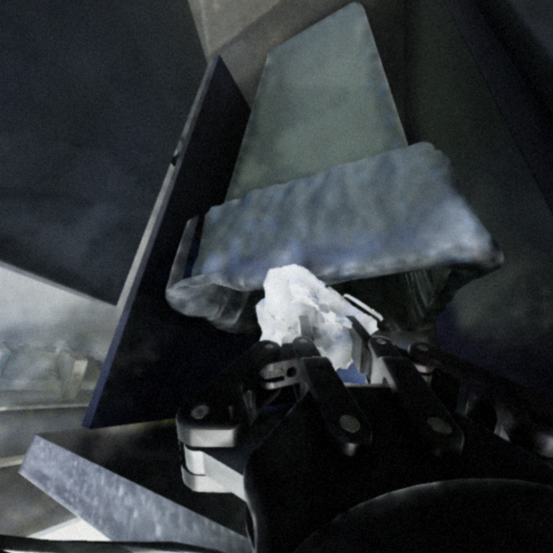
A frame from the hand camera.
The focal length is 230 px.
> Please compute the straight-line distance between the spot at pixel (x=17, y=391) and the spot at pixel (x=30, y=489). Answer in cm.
About 18.1 centimeters.
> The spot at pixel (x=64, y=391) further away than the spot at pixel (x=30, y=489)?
Yes
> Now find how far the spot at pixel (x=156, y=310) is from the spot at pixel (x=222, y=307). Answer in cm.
Estimated: 10.3 centimeters.
